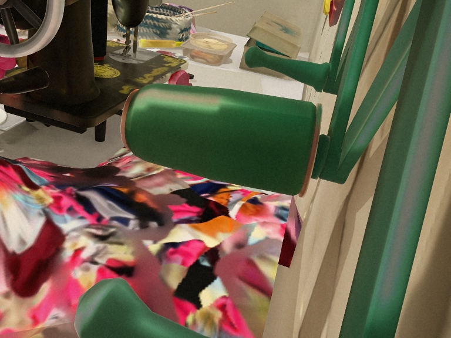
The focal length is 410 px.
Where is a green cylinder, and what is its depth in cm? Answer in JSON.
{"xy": [187, 134], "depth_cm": 23.2}
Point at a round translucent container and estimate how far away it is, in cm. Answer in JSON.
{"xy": [214, 42], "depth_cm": 113.7}
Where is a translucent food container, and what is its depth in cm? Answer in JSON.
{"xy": [200, 55], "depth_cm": 107.3}
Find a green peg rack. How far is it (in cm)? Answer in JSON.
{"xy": [414, 123], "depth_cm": 10.2}
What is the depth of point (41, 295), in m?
0.330
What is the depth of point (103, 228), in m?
0.386
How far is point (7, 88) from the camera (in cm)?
45.9
